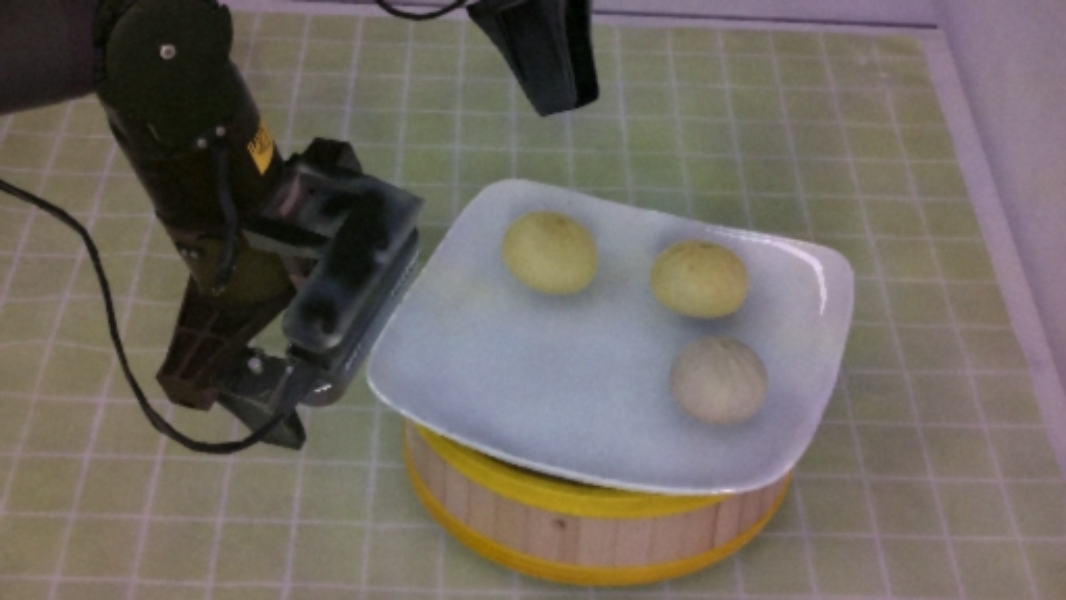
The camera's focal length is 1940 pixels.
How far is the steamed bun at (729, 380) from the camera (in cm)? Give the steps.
Physical size ≈ 5.1 cm
Edge pixels: (668, 380), (768, 380)
Size in pixels = 768 - 668 = 100 px
Depth = focal length × physical size / size in pixels = 1940 × 5.1 / 100 = 98.9 cm
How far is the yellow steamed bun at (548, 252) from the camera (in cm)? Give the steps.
Physical size ≈ 5.3 cm
Edge pixels: (502, 252), (597, 252)
Size in pixels = 597 - 502 = 95 px
Depth = focal length × physical size / size in pixels = 1940 × 5.3 / 95 = 108.2 cm
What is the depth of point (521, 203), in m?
1.147
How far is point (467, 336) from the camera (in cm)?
106.4
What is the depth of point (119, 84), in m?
0.729
